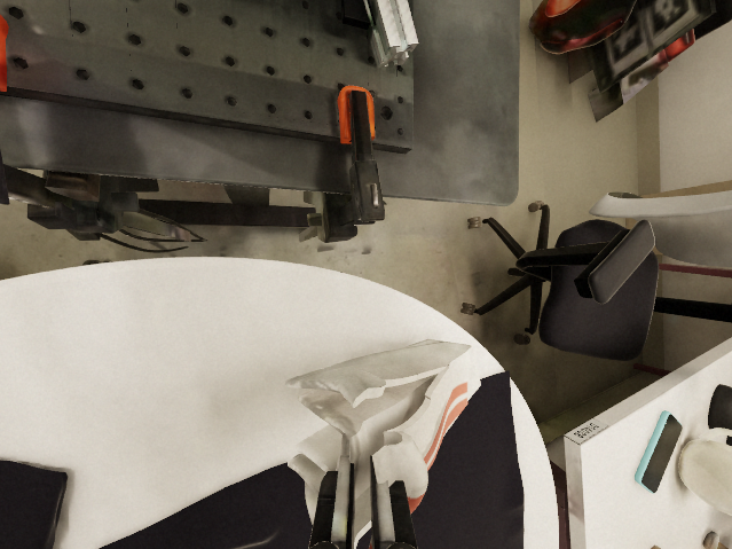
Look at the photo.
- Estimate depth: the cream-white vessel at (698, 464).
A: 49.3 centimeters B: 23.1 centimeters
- A
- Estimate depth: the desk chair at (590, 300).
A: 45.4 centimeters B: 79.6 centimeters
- B
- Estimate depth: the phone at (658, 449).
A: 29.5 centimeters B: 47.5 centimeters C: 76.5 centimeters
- B
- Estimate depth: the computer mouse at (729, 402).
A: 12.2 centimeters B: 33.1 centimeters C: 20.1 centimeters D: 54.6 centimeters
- D
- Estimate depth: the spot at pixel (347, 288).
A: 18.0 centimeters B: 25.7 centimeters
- B
